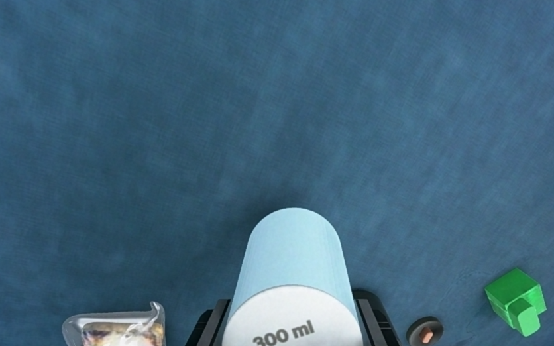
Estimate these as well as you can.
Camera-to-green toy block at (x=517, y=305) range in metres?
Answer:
0.348
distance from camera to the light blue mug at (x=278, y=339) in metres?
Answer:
0.120
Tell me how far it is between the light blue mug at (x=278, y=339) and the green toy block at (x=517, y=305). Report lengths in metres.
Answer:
0.408
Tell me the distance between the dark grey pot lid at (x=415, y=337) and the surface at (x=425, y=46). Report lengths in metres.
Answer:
0.397
